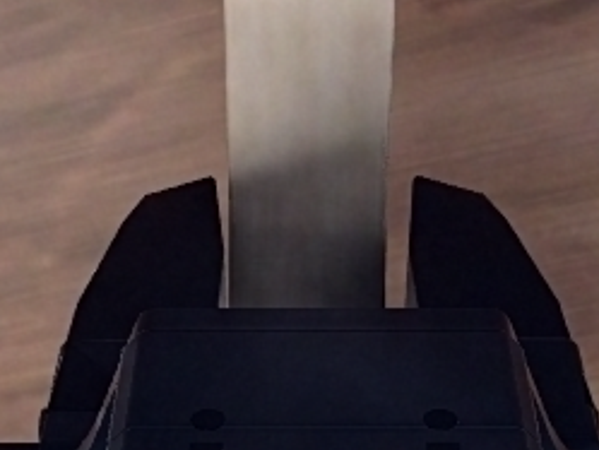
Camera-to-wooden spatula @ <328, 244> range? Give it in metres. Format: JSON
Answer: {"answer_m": 0.183}
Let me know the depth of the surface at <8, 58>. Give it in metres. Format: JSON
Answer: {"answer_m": 0.267}
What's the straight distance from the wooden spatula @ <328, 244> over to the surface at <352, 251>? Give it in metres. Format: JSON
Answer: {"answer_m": 0.003}
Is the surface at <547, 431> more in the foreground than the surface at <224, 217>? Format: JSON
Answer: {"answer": true}
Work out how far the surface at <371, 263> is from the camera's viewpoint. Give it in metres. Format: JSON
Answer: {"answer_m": 0.184}
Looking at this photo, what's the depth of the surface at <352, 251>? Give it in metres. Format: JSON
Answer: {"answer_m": 0.183}
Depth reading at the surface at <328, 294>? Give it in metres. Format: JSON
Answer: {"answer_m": 0.186}
